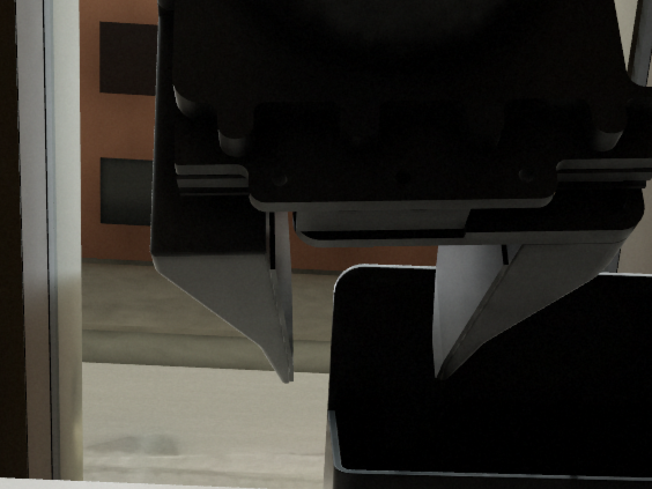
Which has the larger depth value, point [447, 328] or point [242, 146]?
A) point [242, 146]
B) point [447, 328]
B
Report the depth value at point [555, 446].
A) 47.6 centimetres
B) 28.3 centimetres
B
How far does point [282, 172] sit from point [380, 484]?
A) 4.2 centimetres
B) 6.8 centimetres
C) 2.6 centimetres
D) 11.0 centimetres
D
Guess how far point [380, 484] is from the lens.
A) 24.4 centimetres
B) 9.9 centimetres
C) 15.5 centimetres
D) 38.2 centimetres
A
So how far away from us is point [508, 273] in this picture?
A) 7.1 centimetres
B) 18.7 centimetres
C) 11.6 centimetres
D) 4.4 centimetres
B
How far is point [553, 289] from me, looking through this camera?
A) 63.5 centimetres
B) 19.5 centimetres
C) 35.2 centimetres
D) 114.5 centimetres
B
